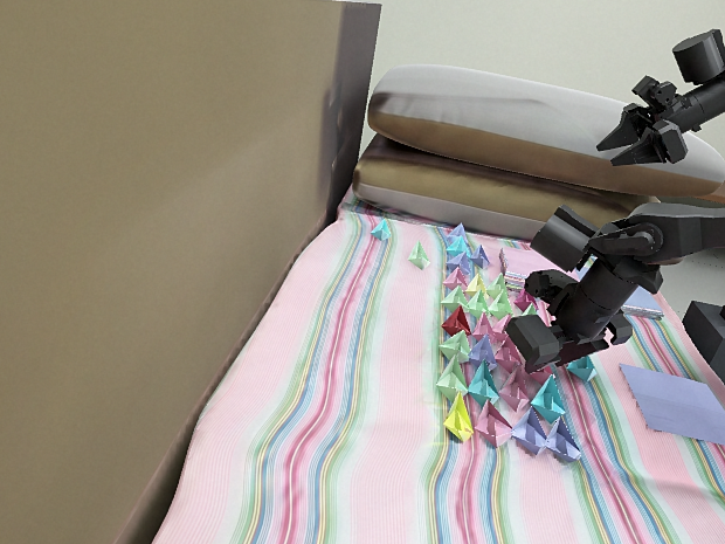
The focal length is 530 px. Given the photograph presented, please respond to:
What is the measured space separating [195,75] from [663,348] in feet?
2.716

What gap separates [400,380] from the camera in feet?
2.273

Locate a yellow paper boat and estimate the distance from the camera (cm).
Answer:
(455, 425), 63.5 cm

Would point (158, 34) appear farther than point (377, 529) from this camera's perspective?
No

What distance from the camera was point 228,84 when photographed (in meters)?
0.507

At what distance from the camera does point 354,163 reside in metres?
1.603

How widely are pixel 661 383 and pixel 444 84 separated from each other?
0.691m

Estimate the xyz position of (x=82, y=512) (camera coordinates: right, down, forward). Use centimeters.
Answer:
(-20.6, 17.7, 41.5)

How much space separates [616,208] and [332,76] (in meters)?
0.666

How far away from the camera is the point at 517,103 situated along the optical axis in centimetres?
105.5

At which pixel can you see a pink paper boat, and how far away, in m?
[512,397], 0.669 m

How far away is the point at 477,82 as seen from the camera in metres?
1.122

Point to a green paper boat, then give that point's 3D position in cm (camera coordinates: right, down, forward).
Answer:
(448,346), at (12.3, 10.6, 76.1)

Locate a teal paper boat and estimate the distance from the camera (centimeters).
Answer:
(552, 404), 68.5 centimeters

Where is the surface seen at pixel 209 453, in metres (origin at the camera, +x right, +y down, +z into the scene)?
(-0.153, 0.182, 0.556)

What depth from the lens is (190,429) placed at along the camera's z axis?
61.8 cm

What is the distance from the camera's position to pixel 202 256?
0.540 meters

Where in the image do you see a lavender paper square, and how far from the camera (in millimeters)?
(678, 414), 717 millimeters

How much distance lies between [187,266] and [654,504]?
0.549m

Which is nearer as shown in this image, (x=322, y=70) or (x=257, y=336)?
(x=257, y=336)

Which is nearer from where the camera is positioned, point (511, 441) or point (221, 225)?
point (221, 225)

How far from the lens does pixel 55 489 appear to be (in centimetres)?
37.1
